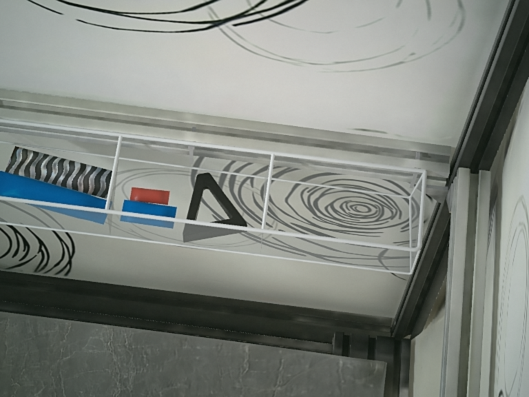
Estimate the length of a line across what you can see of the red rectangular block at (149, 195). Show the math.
Actual size ≈ 3.6 cm
Edge pixels: (131, 193), (168, 198)
Apparent size = √((168 - 131)² + (198 - 193)²) = 37 px
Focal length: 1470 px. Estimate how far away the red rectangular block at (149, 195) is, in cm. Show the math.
Depth = focal length × actual size / apparent size = 1470 × 3.6 / 37 = 143.0 cm
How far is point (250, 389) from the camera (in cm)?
166.1
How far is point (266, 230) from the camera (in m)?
1.31
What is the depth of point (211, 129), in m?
1.36
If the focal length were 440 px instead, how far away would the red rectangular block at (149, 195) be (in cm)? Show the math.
Depth = focal length × actual size / apparent size = 440 × 3.6 / 37 = 42.8 cm
